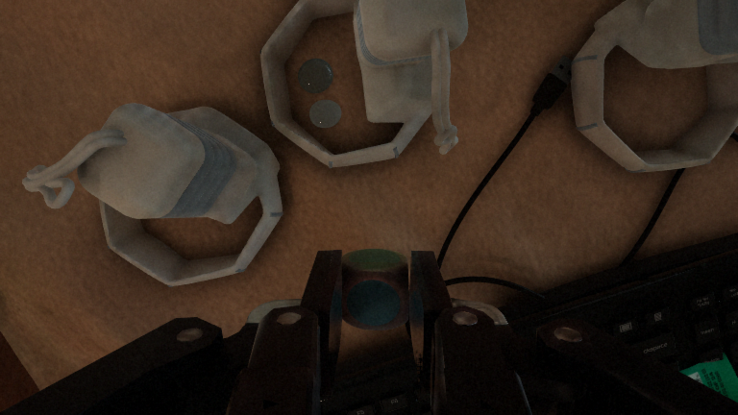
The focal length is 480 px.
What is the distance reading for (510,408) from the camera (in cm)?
6.5

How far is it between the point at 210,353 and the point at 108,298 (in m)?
0.213

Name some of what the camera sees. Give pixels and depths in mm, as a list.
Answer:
- glass bead (313,77): 266 mm
- black usb cable (551,93): 271 mm
- white controller (389,45): 156 mm

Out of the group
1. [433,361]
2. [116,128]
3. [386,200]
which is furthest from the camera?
[386,200]

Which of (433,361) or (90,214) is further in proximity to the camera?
(90,214)

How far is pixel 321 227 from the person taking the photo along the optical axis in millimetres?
276

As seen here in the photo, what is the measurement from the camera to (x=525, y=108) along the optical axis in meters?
0.278

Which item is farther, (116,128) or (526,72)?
(526,72)

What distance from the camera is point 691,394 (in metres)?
0.073

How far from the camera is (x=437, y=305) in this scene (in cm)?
10.6

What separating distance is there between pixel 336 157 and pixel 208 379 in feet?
0.572

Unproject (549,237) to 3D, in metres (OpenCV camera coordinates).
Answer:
(0.107, 0.018, 0.285)

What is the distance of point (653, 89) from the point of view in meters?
0.281

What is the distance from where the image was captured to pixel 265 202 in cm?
25.0

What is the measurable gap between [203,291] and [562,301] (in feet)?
0.674

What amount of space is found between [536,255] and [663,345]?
0.083 meters

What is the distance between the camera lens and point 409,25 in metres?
0.154

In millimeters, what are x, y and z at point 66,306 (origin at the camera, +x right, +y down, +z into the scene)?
(-165, 54, 260)
